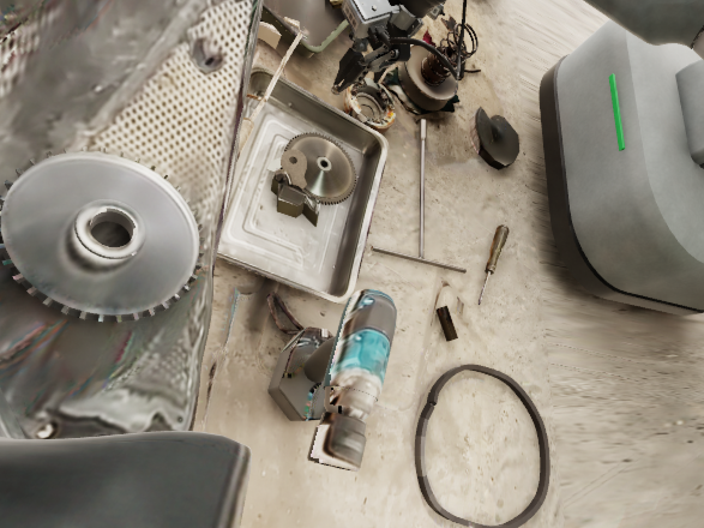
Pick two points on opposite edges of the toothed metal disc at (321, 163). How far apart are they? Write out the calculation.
Physical span ≈ 12.5 cm
Opposite edges: (305, 133), (342, 201)
Span in the image = √((342 − 305)² + (201 − 133)²) = 77 px
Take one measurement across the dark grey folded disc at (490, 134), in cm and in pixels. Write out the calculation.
Physical span ≈ 13.5 cm
Opposite edges: (472, 114), (514, 161)
Span in the image = √((514 − 472)² + (161 − 114)²) = 63 px
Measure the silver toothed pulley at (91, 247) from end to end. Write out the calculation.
Physical span ≈ 10.2 cm
Opposite edges: (60, 310), (136, 157)
Span in the image = √((136 − 60)² + (310 − 157)²) = 171 px
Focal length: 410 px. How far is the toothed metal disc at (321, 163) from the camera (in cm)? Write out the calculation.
Distance = focal length × physical span / span in the image = 410 × 12.5 / 77 = 66.6 cm
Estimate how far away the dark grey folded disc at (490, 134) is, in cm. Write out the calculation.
Distance = focal length × physical span / span in the image = 410 × 13.5 / 63 = 87.9 cm
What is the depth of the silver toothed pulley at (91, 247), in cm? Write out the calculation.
Distance = focal length × physical span / span in the image = 410 × 10.2 / 171 = 24.5 cm
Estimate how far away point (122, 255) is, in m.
0.241
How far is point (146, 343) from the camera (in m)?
0.273
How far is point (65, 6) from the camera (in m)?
0.248
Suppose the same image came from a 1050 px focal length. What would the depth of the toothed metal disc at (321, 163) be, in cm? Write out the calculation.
Distance = focal length × physical span / span in the image = 1050 × 12.5 / 77 = 170.5 cm
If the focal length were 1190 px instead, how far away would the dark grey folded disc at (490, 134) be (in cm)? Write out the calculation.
Distance = focal length × physical span / span in the image = 1190 × 13.5 / 63 = 255.0 cm
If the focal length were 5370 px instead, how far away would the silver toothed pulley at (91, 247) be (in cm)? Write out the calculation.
Distance = focal length × physical span / span in the image = 5370 × 10.2 / 171 = 320.3 cm
